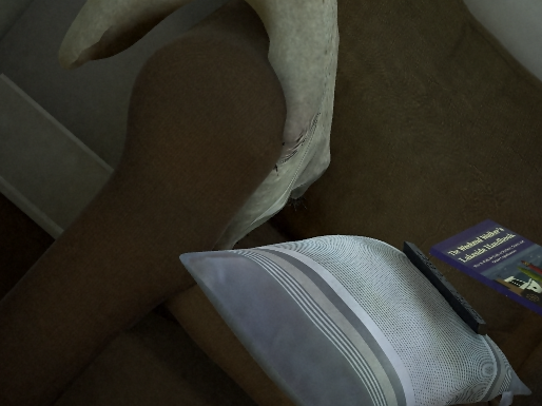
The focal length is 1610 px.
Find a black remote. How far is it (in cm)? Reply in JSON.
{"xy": [442, 286], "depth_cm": 239.8}
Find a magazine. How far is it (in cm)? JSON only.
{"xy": [536, 267], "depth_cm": 224.2}
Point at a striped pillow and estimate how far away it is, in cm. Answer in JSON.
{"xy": [334, 304], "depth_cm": 211.5}
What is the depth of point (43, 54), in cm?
309.7
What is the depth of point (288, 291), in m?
2.09
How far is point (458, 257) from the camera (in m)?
2.22
